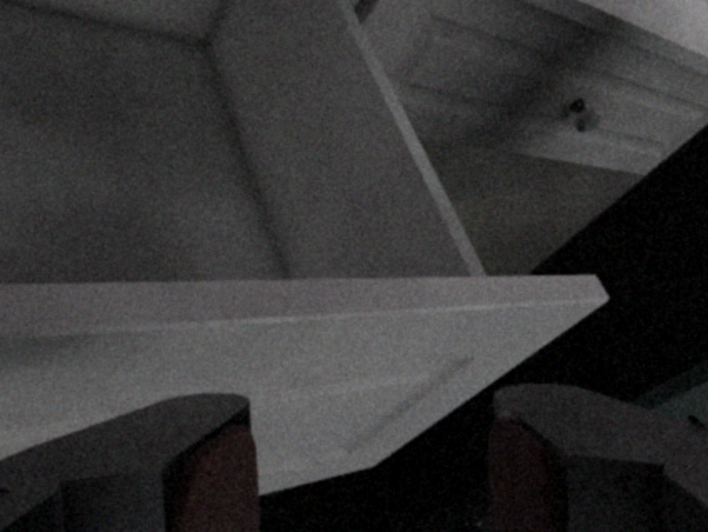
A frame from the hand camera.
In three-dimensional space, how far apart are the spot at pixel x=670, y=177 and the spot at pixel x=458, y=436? 13 inches
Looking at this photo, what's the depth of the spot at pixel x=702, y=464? 3 inches
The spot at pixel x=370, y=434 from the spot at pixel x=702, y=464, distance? 12 inches
